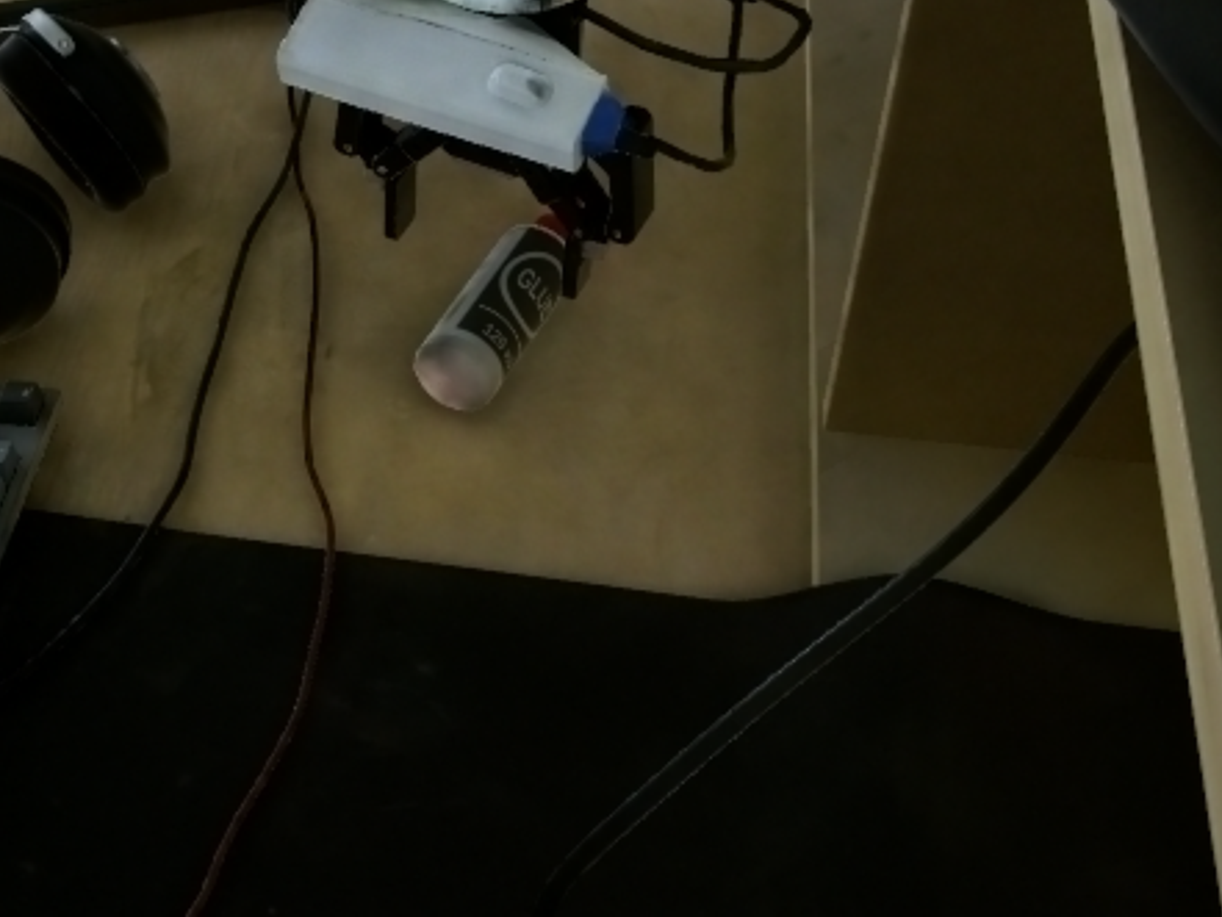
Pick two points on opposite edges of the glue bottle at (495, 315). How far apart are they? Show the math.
Actual span ~ 4.2 cm
Opposite edges: (460, 291), (532, 342)
Span in pixels = sqrt((532 - 460)**2 + (342 - 291)**2) = 88 px
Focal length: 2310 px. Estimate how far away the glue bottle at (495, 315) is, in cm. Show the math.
Depth = focal length * actual span / span in pixels = 2310 * 4.2 / 88 = 110.2 cm
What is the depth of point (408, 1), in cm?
96.1
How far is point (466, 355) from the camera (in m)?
1.069
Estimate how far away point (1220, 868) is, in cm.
36.9
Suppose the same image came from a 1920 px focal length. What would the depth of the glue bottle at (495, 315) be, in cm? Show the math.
Depth = focal length * actual span / span in pixels = 1920 * 4.2 / 88 = 91.6 cm
